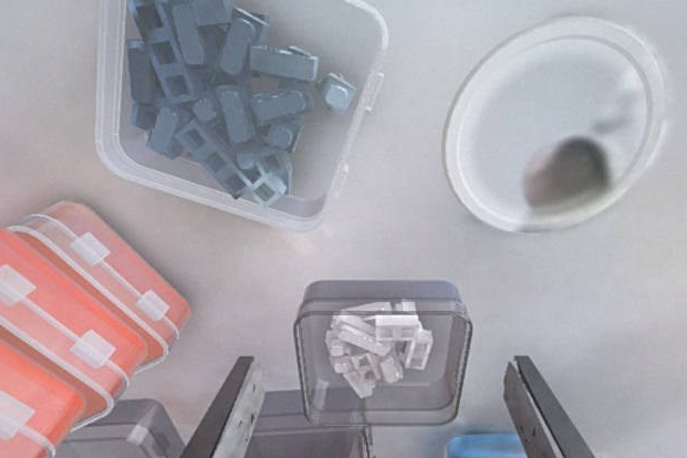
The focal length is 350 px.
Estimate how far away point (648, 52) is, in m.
0.088
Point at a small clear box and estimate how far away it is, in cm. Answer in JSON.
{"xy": [388, 381], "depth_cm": 11.7}
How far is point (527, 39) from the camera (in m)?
0.086
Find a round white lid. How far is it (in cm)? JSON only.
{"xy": [575, 89], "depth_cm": 9.2}
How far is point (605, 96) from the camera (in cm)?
9.3
